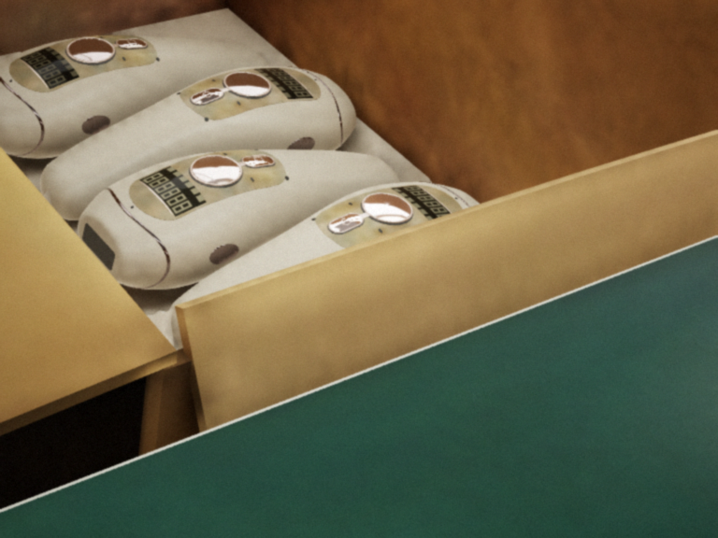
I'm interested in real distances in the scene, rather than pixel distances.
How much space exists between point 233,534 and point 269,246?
0.460m

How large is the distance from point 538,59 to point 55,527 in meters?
0.525

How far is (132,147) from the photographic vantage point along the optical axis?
34.45 inches

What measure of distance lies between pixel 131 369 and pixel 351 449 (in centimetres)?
5.8

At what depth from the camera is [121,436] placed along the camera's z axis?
0.410 m

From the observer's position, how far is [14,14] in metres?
0.956

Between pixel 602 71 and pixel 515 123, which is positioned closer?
pixel 602 71

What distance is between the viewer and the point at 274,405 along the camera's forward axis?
0.399 m

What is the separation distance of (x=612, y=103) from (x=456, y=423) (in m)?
0.420

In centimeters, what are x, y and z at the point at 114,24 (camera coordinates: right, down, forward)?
(-15.3, -15.3, 100.7)

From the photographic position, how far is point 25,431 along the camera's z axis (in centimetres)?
46.2

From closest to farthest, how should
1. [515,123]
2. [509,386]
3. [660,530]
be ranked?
[660,530] → [509,386] → [515,123]

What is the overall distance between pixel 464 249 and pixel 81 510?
0.137 metres

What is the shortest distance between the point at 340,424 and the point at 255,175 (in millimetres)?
460

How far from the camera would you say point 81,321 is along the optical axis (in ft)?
1.249

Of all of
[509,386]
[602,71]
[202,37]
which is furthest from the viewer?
[202,37]

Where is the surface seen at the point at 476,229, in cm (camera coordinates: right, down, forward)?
(3.3, -1.1, 44.6)

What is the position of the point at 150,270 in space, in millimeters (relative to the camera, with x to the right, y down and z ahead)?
(-105, 1, 809)

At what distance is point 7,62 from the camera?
91.3 cm

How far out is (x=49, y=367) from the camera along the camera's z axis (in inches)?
14.49

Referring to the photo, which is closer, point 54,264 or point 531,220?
point 54,264

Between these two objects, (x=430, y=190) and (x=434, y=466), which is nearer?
(x=434, y=466)

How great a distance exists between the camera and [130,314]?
384 mm
